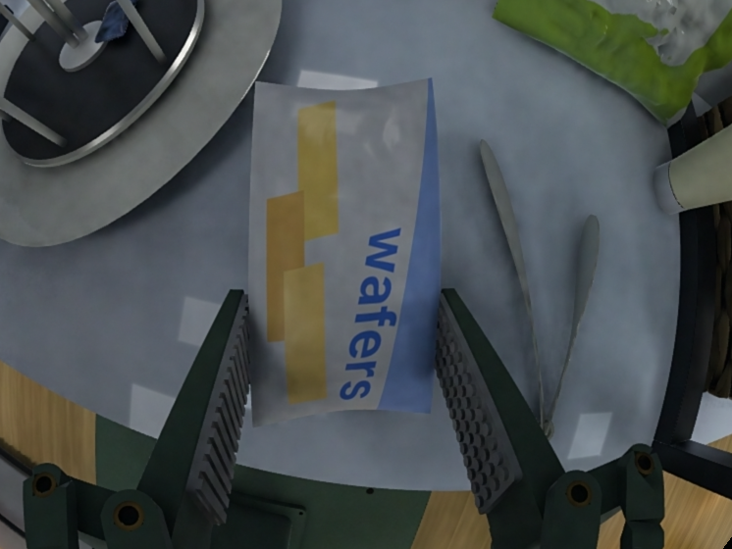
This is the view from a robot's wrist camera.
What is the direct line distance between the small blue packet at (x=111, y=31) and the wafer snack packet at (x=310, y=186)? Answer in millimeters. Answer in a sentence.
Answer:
It's about 188 millimeters.
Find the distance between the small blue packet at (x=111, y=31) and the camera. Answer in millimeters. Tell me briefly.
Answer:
Looks like 133 millimeters.
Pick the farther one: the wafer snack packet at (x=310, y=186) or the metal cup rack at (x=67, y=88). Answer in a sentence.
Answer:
The metal cup rack is deeper.
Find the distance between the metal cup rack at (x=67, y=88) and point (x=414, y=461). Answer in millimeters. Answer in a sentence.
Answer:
It's about 307 millimeters.
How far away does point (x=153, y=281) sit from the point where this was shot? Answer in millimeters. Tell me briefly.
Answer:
Maybe 162 millimeters.
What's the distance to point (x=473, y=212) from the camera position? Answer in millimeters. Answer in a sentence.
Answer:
That's 184 millimeters.
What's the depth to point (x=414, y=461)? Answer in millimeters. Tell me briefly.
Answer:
Around 173 millimeters.
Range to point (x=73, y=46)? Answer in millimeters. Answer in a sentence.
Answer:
I'd say 128 millimeters.
